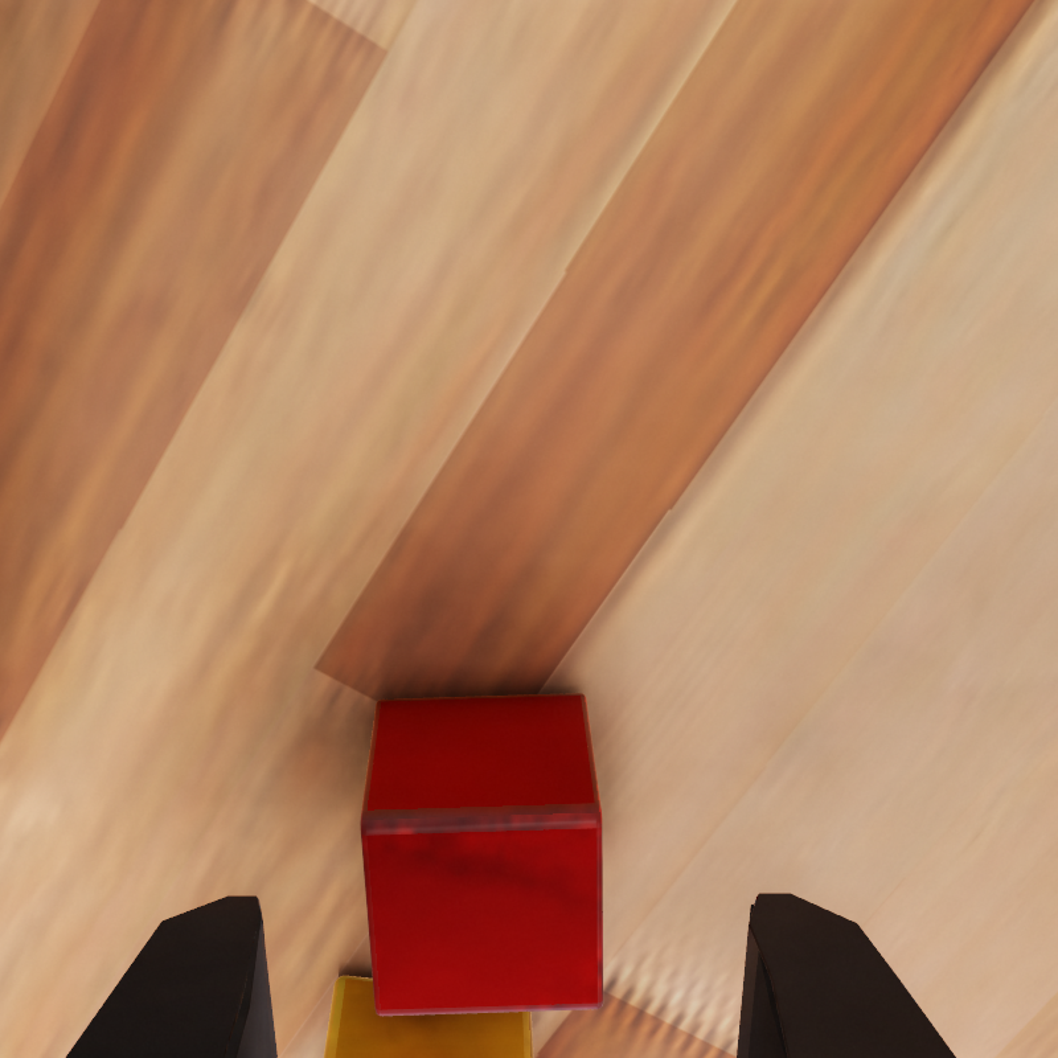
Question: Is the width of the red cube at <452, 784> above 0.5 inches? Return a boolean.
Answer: true

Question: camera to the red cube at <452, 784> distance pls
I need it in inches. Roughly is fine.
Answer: Roughly 7 inches.

